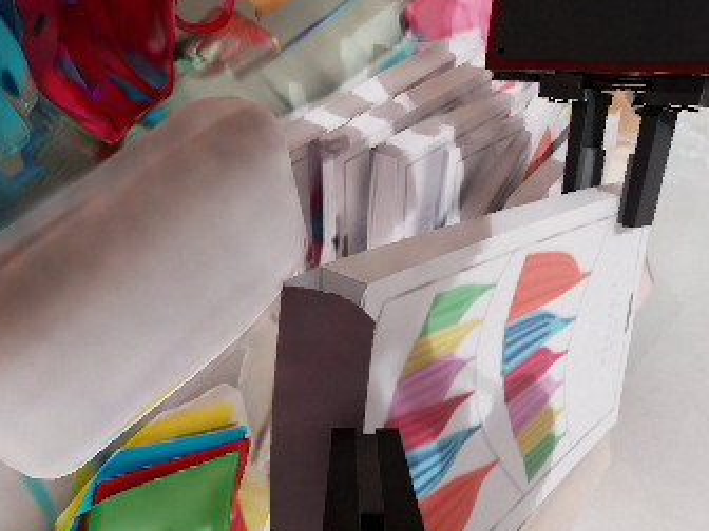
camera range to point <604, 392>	388 mm
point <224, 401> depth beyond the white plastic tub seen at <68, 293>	203 mm
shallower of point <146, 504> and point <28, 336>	Point <28, 336>
